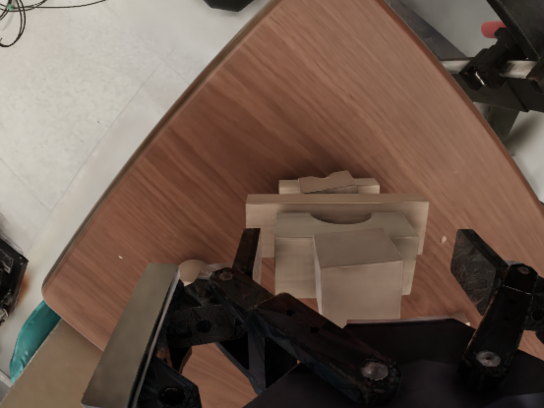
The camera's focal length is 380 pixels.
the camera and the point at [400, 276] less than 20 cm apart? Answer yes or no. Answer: Yes.
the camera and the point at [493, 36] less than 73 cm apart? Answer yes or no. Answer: Yes.
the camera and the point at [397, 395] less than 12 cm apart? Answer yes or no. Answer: Yes.
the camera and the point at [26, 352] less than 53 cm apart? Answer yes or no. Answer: Yes.
